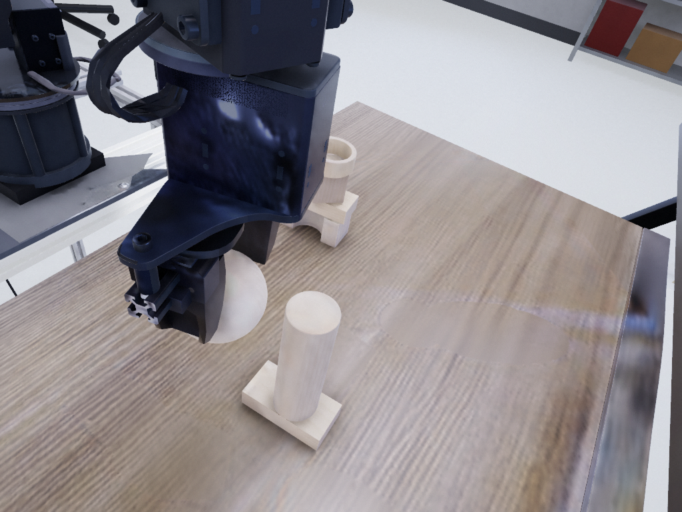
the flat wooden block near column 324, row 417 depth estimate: 30.2 centimetres
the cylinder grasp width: 2.9 centimetres
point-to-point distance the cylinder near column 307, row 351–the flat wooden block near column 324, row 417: 7.9 centimetres
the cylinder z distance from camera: 24.6 centimetres
